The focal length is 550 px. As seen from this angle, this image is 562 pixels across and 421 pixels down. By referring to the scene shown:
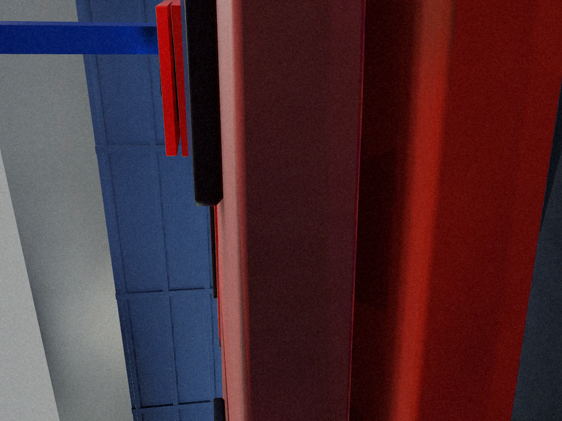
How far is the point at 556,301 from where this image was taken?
1.366 metres

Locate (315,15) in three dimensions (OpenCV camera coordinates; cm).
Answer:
(0.5, -2.9, 8.1)

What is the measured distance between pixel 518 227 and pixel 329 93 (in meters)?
0.038

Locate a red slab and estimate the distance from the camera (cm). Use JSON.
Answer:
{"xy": [168, 102], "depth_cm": 102.2}

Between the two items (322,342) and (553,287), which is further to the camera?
(553,287)

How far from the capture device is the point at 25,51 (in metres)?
1.596

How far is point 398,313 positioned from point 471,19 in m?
0.053

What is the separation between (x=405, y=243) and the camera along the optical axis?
3.82 inches

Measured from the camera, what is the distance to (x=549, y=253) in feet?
4.557

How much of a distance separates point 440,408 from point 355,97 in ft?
0.188

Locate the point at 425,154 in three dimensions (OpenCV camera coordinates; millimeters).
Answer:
(23, -9, 86)

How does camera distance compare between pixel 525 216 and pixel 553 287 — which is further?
pixel 553 287

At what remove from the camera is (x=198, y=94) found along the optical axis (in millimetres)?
170

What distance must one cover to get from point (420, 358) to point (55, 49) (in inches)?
67.90

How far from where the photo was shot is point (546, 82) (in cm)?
8.2

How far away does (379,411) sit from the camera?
0.118 meters

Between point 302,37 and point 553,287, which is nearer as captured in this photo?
point 302,37

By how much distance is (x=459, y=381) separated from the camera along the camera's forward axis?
0.097 metres
